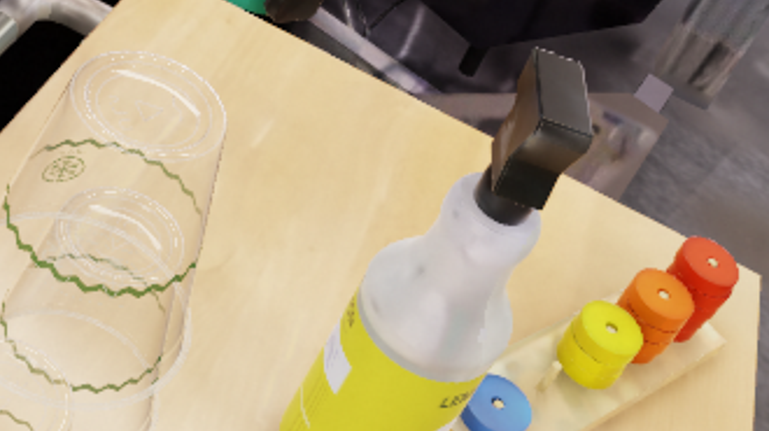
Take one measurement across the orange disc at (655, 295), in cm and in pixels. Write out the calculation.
Physical size ≈ 3.6 cm
Edges: (633, 279), (687, 320)
Size in pixels = √((687 − 633)² + (320 − 279)²) = 68 px
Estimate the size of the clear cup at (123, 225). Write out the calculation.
Physical size ≈ 13.0 cm
Edges: (13, 393), (214, 89)
Size in pixels = √((214 − 13)² + (393 − 89)²) = 364 px
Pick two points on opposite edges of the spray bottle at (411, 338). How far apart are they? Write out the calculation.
Physical size ≈ 6.5 cm
Edges: (349, 302), (481, 379)
Size in pixels = √((481 − 349)² + (379 − 302)²) = 153 px
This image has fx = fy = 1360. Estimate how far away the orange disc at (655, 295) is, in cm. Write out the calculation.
Depth = focal length × physical size ÷ size in pixels = 1360 × 3.6 ÷ 68 = 72.0 cm
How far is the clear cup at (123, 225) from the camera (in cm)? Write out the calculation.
Depth = focal length × physical size ÷ size in pixels = 1360 × 13.0 ÷ 364 = 48.6 cm
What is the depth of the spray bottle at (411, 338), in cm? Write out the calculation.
Depth = focal length × physical size ÷ size in pixels = 1360 × 6.5 ÷ 153 = 57.8 cm
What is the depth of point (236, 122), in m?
0.811
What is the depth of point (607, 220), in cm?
88.3
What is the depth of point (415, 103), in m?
0.896
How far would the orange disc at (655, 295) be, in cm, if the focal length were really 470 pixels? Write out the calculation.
Depth = focal length × physical size ÷ size in pixels = 470 × 3.6 ÷ 68 = 24.9 cm
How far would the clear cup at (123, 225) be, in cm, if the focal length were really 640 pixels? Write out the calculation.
Depth = focal length × physical size ÷ size in pixels = 640 × 13.0 ÷ 364 = 22.9 cm
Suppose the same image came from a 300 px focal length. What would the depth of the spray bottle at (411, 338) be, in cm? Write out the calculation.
Depth = focal length × physical size ÷ size in pixels = 300 × 6.5 ÷ 153 = 12.7 cm
